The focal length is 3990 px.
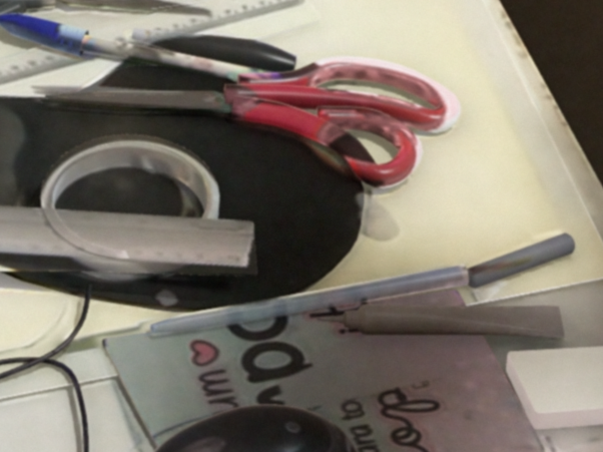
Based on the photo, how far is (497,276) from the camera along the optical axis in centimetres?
200.2

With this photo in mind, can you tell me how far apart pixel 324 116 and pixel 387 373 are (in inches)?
6.86

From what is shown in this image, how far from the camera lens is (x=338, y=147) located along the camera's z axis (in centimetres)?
205.6

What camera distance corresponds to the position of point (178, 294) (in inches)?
78.21

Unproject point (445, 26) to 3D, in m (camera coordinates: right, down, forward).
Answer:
(0.077, -0.107, 2.144)

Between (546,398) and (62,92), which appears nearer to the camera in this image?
(546,398)

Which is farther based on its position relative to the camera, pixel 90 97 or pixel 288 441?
pixel 90 97

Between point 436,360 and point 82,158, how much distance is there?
216 mm

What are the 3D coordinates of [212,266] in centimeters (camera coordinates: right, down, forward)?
(-4.4, 2.0, 197.1)

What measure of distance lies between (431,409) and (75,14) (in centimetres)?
33.8

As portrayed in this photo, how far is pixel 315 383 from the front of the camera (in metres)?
1.95

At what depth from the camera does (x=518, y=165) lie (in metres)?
2.07

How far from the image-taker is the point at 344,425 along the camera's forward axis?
193.1cm

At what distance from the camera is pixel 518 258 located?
6.582 feet

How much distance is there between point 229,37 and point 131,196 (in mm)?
124

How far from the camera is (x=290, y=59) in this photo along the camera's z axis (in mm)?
2104
